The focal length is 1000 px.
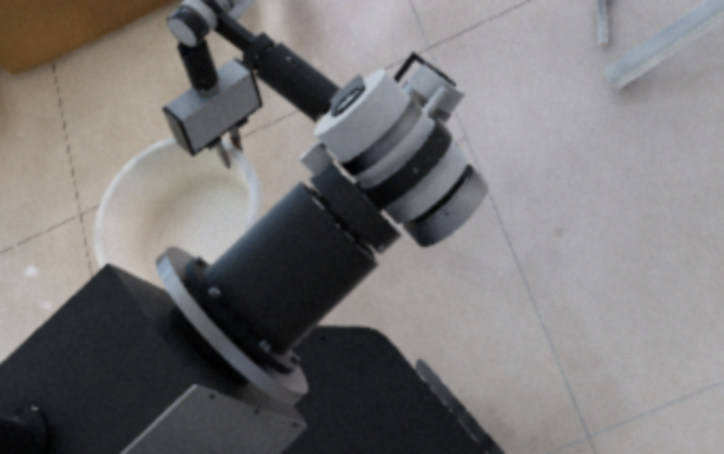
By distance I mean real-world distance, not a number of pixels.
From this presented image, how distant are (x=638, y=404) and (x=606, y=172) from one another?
406 millimetres

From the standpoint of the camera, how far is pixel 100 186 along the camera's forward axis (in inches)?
83.64

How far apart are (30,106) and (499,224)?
3.703 ft

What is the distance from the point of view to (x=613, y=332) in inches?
64.87

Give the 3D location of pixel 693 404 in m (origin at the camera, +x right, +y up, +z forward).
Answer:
(0.524, -0.279, 1.568)

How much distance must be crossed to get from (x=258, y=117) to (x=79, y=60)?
0.500 meters

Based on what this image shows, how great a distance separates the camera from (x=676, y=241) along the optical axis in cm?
165.7

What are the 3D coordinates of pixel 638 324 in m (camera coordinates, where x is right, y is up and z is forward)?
(0.457, -0.160, 1.637)

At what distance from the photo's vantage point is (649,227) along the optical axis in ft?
5.516

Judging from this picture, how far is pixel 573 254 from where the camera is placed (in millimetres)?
1714

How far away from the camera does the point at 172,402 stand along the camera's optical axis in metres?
0.906

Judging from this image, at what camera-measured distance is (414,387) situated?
1.404m

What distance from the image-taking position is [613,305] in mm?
1662

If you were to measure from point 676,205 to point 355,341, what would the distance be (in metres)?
0.619

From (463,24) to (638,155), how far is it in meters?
0.449

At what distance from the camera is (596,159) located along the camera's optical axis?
1.753 meters

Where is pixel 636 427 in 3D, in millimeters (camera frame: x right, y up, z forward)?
(437, -318, 1588)
